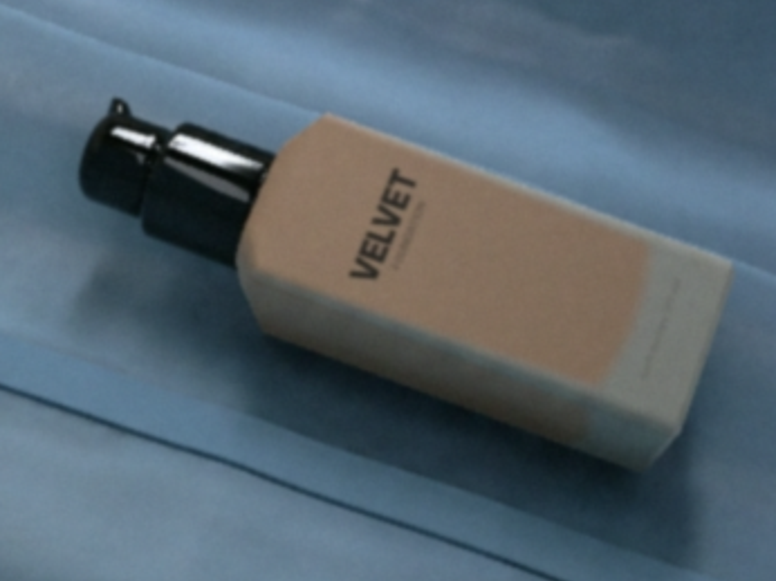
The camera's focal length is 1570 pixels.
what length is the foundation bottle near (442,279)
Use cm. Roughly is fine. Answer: 8 cm
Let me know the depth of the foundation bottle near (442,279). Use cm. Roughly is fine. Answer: 22 cm
